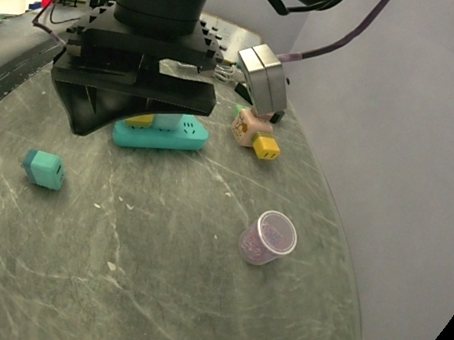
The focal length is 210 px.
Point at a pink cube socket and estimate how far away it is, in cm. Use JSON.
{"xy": [239, 129], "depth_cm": 40.3}
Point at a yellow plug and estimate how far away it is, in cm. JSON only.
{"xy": [267, 147], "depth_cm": 35.5}
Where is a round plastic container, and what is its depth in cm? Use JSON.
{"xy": [247, 238], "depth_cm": 23.4}
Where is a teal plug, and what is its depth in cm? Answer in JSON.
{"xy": [42, 170], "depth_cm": 18.1}
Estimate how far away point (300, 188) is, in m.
0.385
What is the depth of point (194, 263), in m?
0.217
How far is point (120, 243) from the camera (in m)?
0.202
